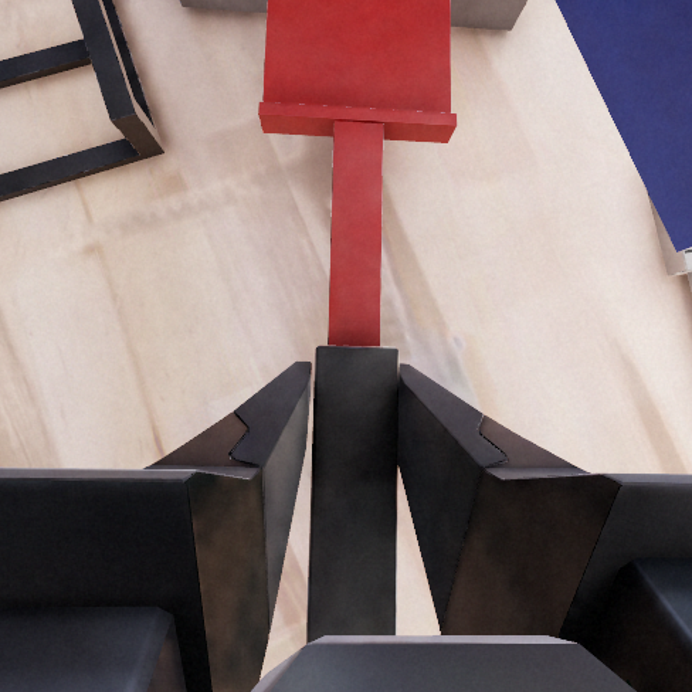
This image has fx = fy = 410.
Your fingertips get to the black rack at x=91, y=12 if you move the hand 0.10 metres to the left, 0.11 metres up and 0.11 metres forward.
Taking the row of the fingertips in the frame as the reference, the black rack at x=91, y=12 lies above it.
